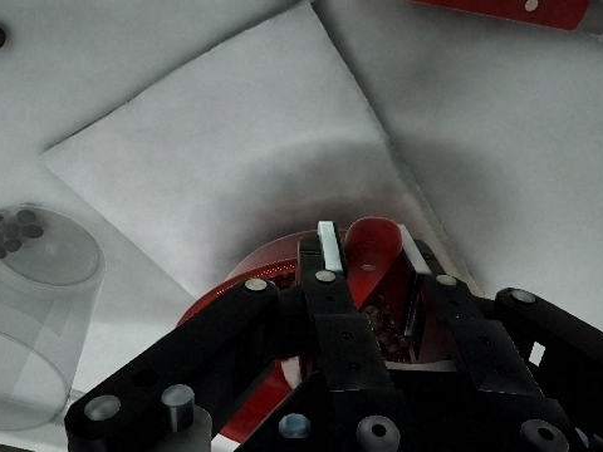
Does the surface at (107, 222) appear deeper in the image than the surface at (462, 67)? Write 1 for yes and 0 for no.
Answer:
1
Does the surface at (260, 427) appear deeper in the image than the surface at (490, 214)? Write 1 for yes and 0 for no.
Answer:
0
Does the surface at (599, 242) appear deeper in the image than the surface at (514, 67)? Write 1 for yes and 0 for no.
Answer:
1
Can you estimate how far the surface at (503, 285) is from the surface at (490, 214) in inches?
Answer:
2.3
